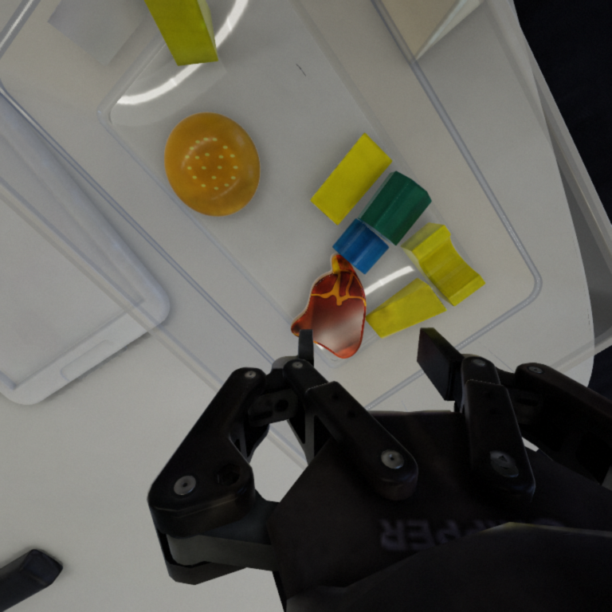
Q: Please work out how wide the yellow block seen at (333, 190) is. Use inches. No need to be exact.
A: 1 in
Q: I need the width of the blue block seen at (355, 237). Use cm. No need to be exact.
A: 4 cm
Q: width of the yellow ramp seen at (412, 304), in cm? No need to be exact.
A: 3 cm
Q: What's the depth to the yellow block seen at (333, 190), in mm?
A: 218 mm
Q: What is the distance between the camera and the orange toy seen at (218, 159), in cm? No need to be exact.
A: 21 cm
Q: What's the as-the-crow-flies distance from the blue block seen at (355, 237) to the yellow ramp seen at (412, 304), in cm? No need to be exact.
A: 7 cm
